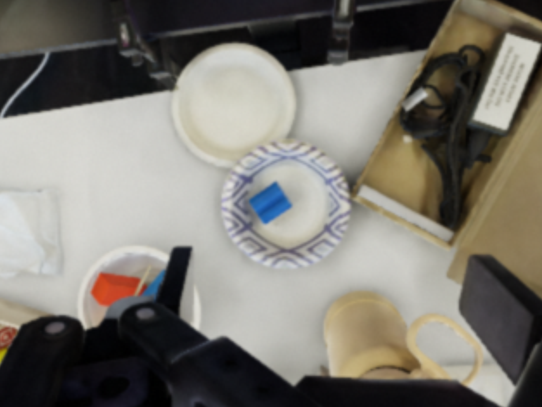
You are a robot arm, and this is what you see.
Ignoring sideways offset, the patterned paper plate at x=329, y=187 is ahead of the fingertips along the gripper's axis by 16 inches.
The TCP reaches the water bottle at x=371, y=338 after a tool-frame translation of 4 inches right, 8 inches down and 9 inches forward.
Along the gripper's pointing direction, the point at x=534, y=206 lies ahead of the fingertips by 13 inches.
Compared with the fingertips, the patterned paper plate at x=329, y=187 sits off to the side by 3 inches right.
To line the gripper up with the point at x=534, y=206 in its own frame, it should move 11 inches right and 4 inches down.
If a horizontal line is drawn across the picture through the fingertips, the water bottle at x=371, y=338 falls below it.
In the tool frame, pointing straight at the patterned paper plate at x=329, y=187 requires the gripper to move down.
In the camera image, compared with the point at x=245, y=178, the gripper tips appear lower.
